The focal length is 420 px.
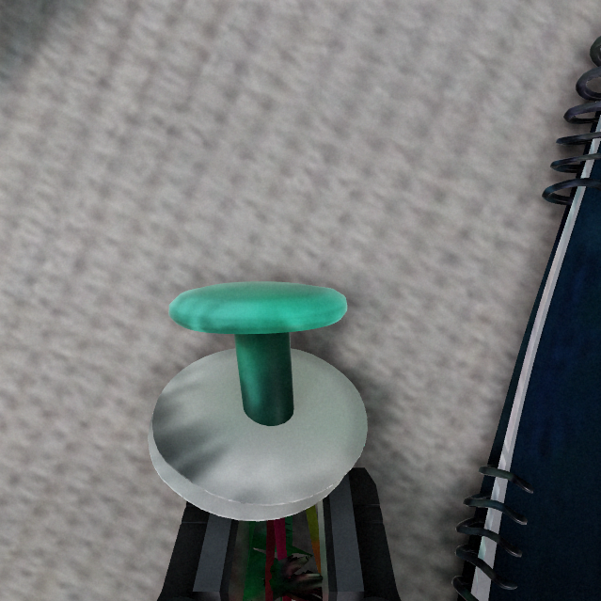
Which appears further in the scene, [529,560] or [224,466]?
[529,560]

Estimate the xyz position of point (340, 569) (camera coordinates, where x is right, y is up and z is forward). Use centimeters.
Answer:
(0.8, -5.2, 8.2)

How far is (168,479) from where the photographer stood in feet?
0.29

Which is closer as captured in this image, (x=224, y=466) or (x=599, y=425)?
(x=224, y=466)

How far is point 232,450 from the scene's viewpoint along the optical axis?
9.2 centimetres

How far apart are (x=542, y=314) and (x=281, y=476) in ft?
0.28

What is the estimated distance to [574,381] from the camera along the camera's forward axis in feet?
0.39

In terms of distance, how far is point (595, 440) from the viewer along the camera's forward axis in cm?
12.0

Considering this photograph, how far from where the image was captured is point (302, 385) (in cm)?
11.2

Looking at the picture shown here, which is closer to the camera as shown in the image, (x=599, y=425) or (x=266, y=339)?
(x=266, y=339)

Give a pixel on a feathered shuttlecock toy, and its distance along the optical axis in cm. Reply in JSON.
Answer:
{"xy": [256, 440], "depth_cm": 9.5}

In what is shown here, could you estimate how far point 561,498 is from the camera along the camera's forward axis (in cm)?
12.1

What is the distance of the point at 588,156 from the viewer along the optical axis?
112mm

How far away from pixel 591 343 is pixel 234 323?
101mm

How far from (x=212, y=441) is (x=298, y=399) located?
24mm

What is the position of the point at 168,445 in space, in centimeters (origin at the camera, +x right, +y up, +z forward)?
(-2.9, -3.2, 9.2)

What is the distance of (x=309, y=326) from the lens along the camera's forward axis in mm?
84
